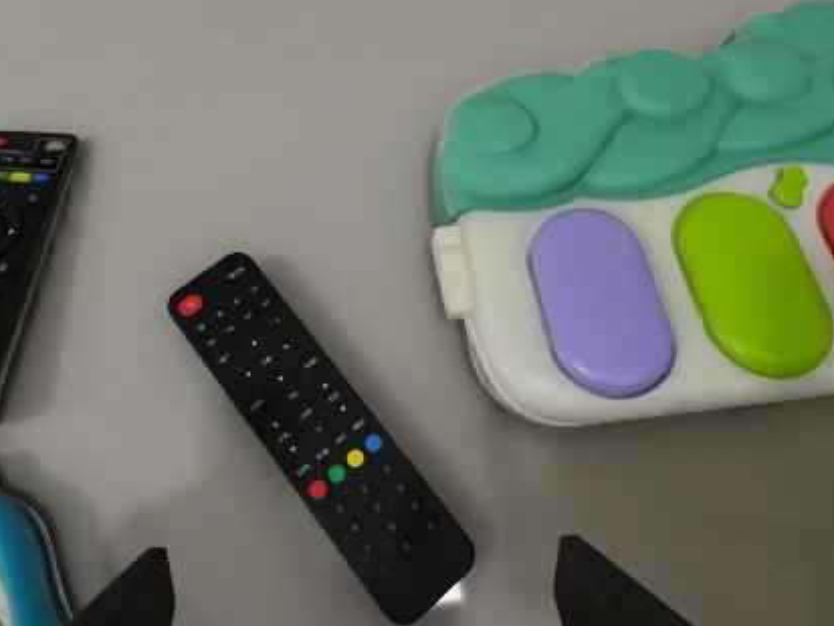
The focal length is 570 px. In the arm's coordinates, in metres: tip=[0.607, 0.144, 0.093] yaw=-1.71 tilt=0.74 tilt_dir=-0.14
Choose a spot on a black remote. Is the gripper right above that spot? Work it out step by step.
Black remote: pixel (368, 497)
Spot straight below the gripper: (359, 532)
Gap right in the picture ≈ 0.004 m
Gap up in the picture ≈ 0.012 m
Picture right, in the arm's axes = (cos(yaw), sin(yaw)) = (cos(-1.71), sin(-1.71)) = (-0.139, -0.990)
Picture up, in the arm's axes = (-sin(yaw), cos(yaw)) = (0.990, -0.139)
Move = gap right × picture right + gap up × picture up = 0.004 × (-0.139, -0.990) + 0.012 × (0.990, -0.139) = (0.011, -0.006) m
Goal = tip + move = (0.607, 0.144) + (0.011, -0.006) = (0.618, 0.138) m
Length of the move = √(0.011² + (-0.006)²) = 0.013 m
Lined up (within 0.02 m)? 0.013 < 0.02, so yes
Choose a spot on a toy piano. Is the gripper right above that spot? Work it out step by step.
Toy piano: pixel (786, 138)
Spot straight below the gripper: (359, 532)
Gap right in the picture ≈ 0.188 m
Gap up in the picture ≈ 0.150 m
Picture right, in the arm's axes = (cos(yaw), sin(yaw)) = (cos(-1.71), sin(-1.71)) = (-0.139, -0.990)
Picture up, in the arm's axes = (-sin(yaw), cos(yaw)) = (0.990, -0.139)
Move = gap right × picture right + gap up × picture up = 0.188 × (-0.139, -0.990) + 0.150 × (0.990, -0.139) = (0.122, -0.207) m
Goal = tip + move = (0.607, 0.144) + (0.122, -0.207) = (0.729, -0.063) m
Length of the move = √(0.122² + (-0.207)²) = 0.240 m
Lined up (within 0.02 m)? 0.240 ≥ 0.02, so no
